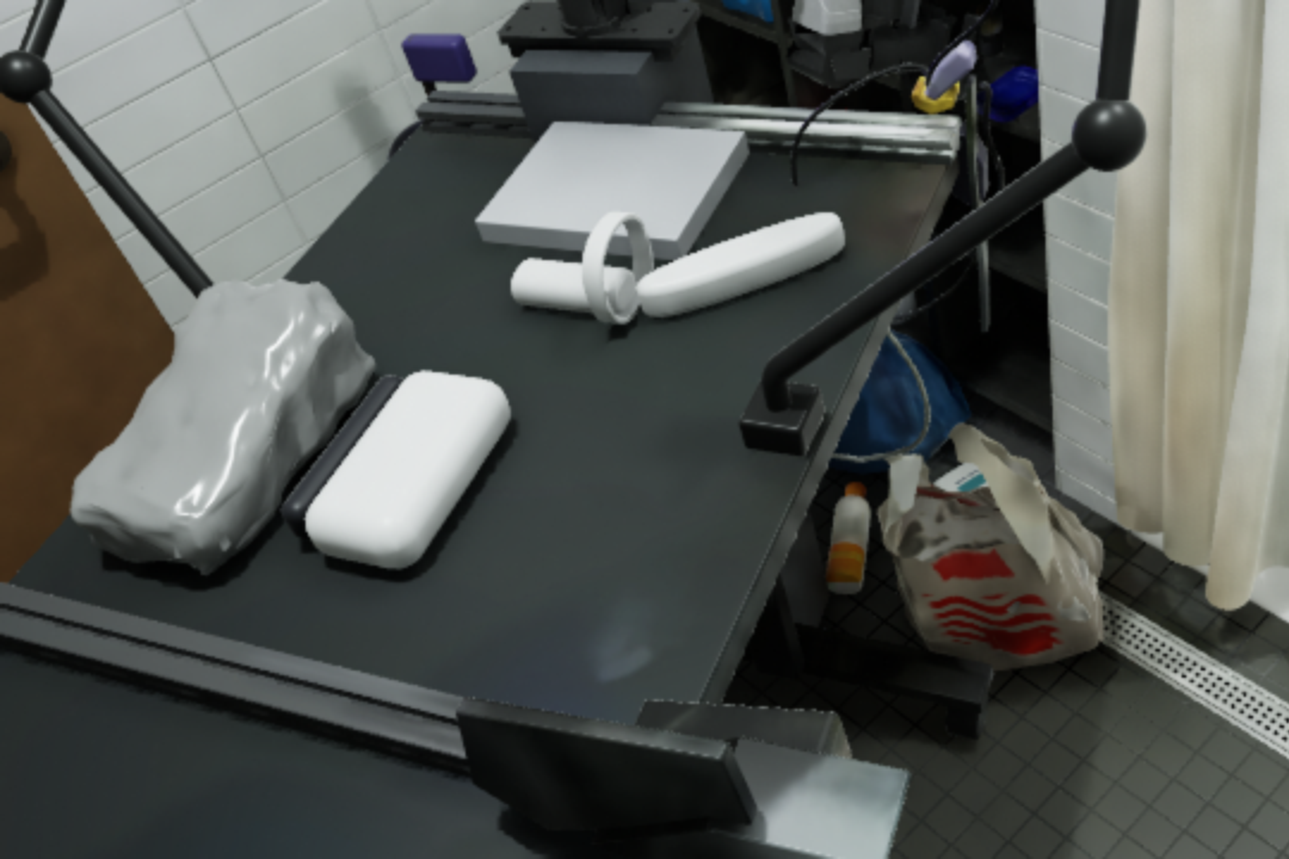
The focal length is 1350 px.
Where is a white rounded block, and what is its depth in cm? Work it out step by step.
Pixel: (397, 476)
Edge pixels: (335, 555), (455, 374)
Size in pixels = √((455 − 335)² + (555 − 374)²) = 217 px
Physical size ≈ 16.9 cm
Depth = focal length × physical size ÷ size in pixels = 1350 × 16.9 ÷ 217 = 105.1 cm
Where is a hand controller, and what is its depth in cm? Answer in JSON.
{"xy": [621, 299], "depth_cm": 114.7}
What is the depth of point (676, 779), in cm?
71.4
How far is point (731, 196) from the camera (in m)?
1.26
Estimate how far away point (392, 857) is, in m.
0.83
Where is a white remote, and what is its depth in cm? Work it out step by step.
Pixel: (693, 282)
Edge pixels: (639, 300), (842, 229)
Size in pixels = √((842 − 639)² + (300 − 229)²) = 215 px
Physical size ≈ 18.2 cm
Depth = focal length × physical size ÷ size in pixels = 1350 × 18.2 ÷ 215 = 114.3 cm
